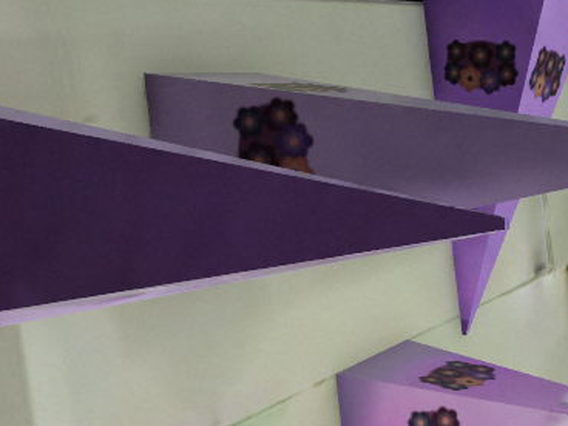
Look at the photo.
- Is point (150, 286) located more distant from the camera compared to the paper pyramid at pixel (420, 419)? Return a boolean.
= false
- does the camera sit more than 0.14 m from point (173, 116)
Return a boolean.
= true
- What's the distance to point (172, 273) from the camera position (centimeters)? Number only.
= 16.0
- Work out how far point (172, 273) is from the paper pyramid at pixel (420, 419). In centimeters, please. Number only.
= 23.7
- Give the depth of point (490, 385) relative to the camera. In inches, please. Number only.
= 15.2
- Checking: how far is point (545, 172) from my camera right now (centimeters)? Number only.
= 28.0
